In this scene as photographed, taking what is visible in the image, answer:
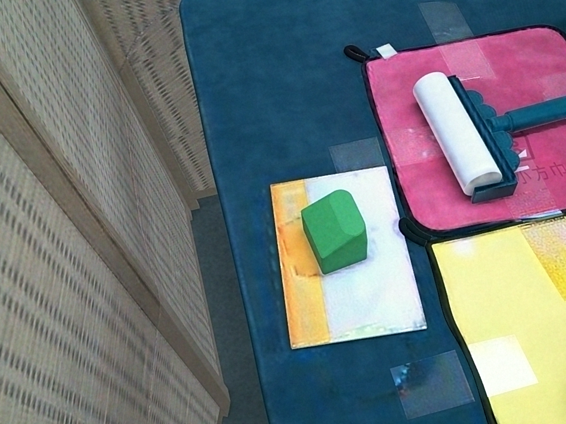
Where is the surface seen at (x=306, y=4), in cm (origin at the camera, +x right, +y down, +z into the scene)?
(3.5, -31.2, 90.5)

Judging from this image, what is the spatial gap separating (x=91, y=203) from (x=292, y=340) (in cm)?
25.6

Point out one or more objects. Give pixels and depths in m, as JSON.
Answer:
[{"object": "white lint roller", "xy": [467, 131], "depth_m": 0.692}, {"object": "green toy block", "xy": [329, 244], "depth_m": 0.628}]

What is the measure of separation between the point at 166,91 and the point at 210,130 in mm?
476

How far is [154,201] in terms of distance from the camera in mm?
1138

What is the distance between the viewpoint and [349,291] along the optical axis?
653mm

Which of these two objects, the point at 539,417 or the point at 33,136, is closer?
the point at 33,136

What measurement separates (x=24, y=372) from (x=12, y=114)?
0.748 ft

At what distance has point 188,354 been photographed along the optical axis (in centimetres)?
100.8

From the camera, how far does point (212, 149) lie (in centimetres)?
77.9

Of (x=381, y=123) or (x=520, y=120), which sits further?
(x=381, y=123)

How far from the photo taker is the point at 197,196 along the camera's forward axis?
1570 mm

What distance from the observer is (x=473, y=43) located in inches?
32.50

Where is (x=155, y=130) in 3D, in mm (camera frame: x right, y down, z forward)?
(-277, -177, 1313)

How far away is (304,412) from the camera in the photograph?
0.596 metres

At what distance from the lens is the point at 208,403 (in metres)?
1.168

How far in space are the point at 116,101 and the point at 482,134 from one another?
64.2 centimetres

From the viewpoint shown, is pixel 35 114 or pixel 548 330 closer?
pixel 35 114
